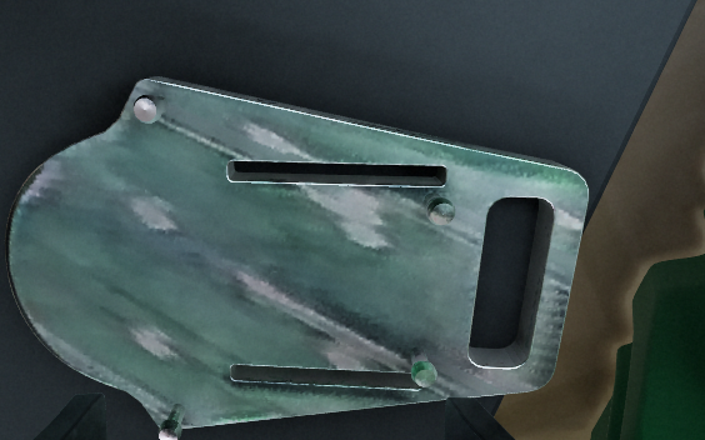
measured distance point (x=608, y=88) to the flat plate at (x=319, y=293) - 16.4 cm
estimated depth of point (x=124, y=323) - 28.5 cm
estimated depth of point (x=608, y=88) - 29.1 cm
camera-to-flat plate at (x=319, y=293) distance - 28.7 cm
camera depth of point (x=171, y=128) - 26.0 cm
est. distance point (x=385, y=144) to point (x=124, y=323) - 16.0 cm
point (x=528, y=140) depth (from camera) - 29.5 cm
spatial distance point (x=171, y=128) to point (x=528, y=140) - 16.9 cm
